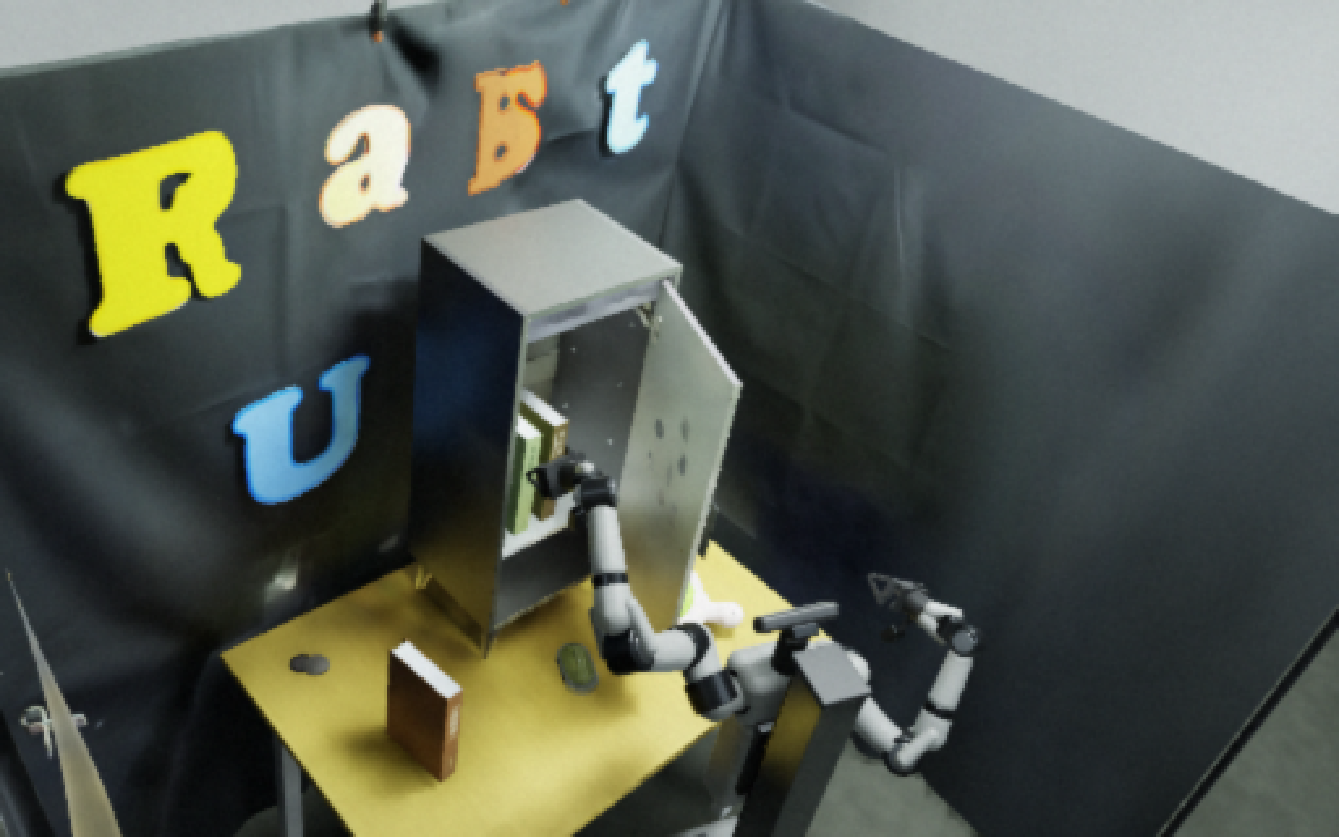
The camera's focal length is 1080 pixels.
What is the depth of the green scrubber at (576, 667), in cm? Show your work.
Real size ≈ 13.1 cm
Edge pixels: (568, 643), (586, 695)
Apparent size = √((586 − 568)² + (695 − 643)²) = 55 px
Distance from the camera = focal length × real size ÷ apparent size = 1080 × 13.1 ÷ 55 = 257.2 cm
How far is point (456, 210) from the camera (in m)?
2.301
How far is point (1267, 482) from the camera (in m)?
2.318
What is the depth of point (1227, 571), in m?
2.461
